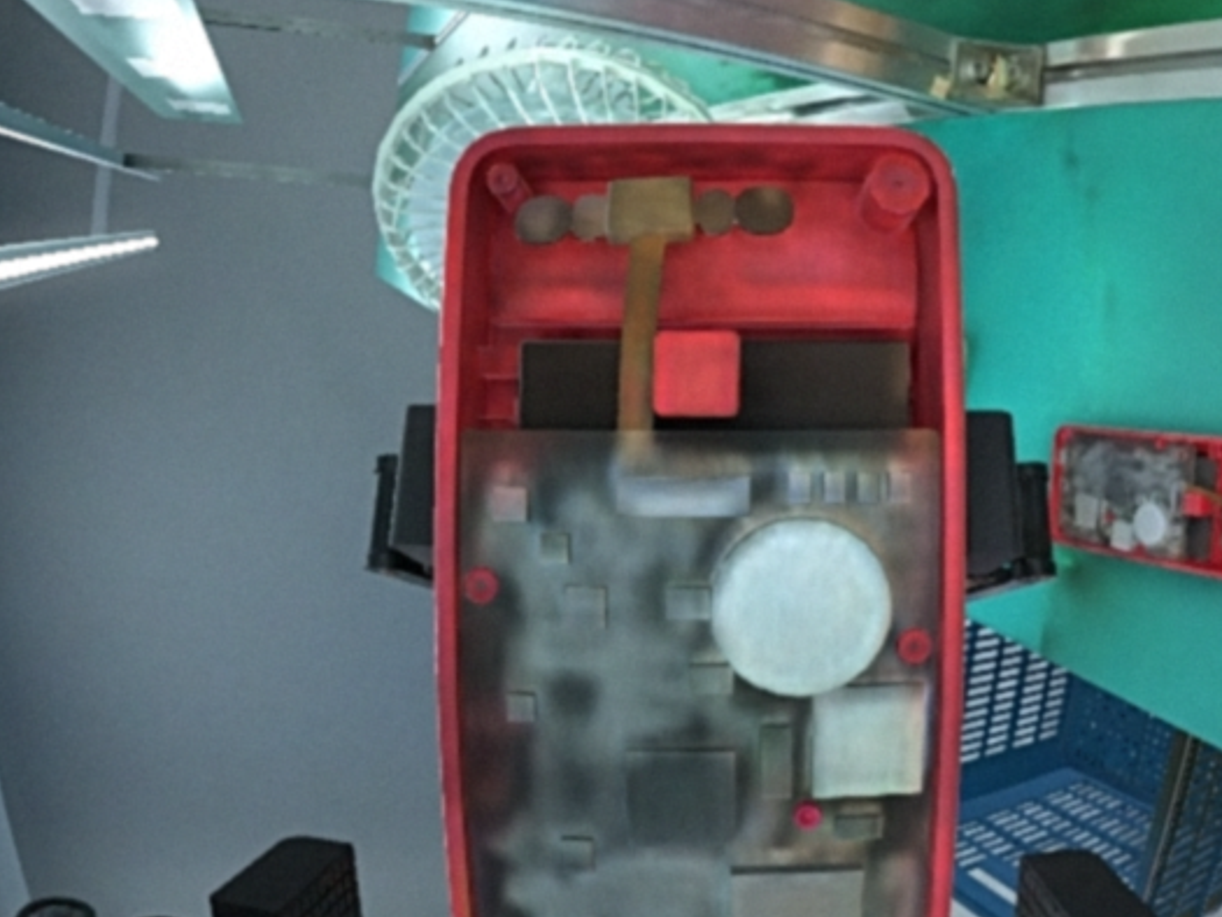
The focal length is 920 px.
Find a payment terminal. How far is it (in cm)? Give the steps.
Position in the image: (673, 873)
Endpoints: (435, 601), (965, 601)
Apparent span = 965 − 435 = 530 px
Physical span ≈ 6.2 cm
Depth = focal length × physical span ÷ apparent span = 920 × 6.2 ÷ 530 = 10.8 cm
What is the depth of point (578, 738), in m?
0.103
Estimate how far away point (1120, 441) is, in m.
0.428
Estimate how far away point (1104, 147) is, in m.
0.455
